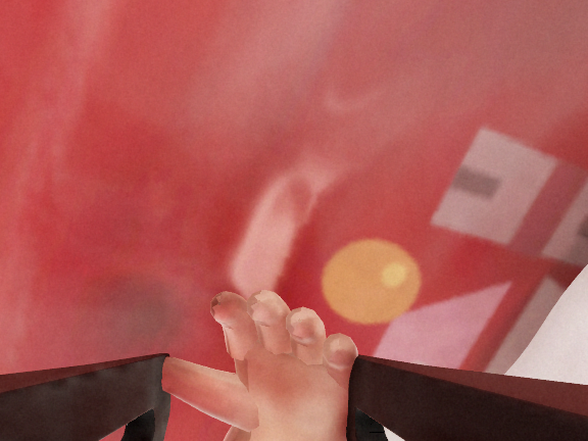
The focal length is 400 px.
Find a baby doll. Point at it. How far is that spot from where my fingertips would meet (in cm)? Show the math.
Where the fingertips would meet: at (255, 380), depth: about 9.9 cm
Baby doll: at (272, 352), depth: about 9.0 cm
Ahead = object depth - fingertip depth = 9.0 - 9.9 = -0.9 cm
Right of the fingertips: about 0.4 cm
Down from the fingertips: about -1.0 cm
Distance = sqrt(ahead^2 + right^2 + down^2) = sqrt((-0.9)^2 + 0.4^2 + (-1.0)^2) = 1.4 cm
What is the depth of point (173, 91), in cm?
9.1
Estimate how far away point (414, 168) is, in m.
0.109
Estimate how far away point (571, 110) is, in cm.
10.1
